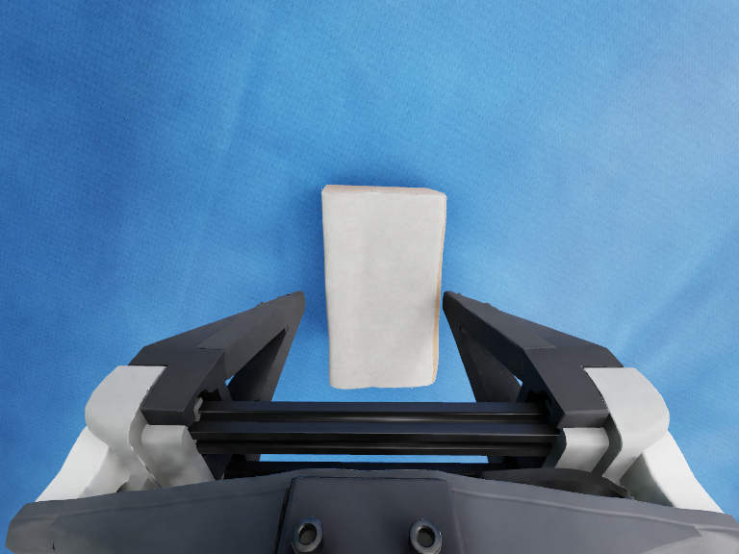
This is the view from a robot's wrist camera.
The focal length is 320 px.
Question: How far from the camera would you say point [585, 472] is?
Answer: Somewhere near 7.7 centimeters.

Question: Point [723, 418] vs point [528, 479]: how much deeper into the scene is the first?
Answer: Around 15.3 centimeters, I think.

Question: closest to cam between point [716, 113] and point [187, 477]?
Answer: Point [187, 477], I think.

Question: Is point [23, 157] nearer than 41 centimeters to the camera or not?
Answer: Yes

